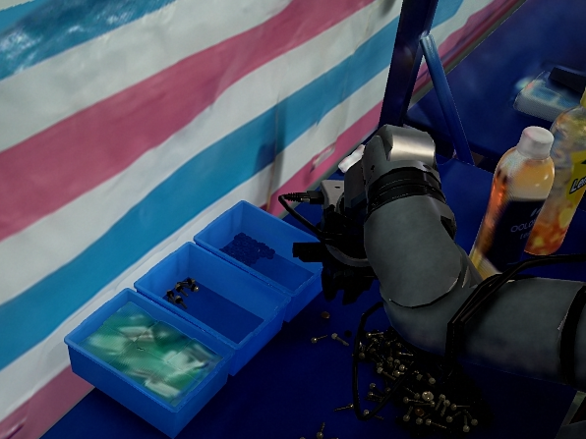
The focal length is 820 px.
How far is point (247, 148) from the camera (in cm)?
98.0
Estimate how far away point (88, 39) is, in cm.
68.8
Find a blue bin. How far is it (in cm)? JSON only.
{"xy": [136, 395], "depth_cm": 75.6}
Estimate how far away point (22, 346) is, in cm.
75.8
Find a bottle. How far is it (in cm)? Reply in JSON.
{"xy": [529, 192], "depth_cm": 81.4}
